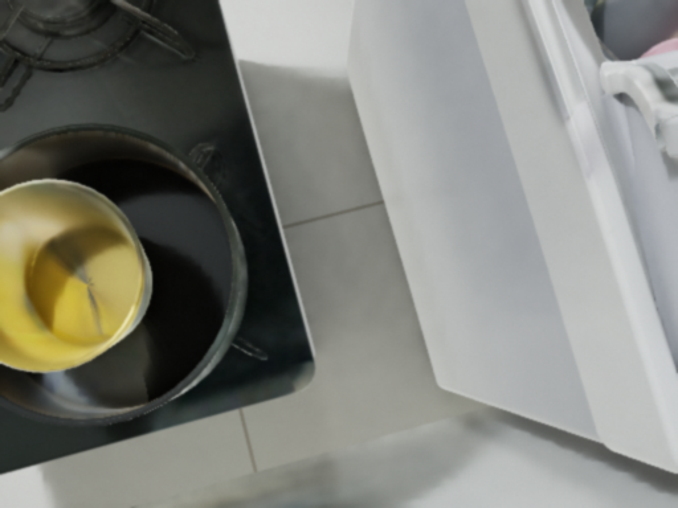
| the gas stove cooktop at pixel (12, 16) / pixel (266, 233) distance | 23.5 centimetres |
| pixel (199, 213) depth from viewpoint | 53.3 centimetres |
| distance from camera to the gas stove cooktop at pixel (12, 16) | 54.8 centimetres |
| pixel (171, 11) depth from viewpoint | 59.1 centimetres |
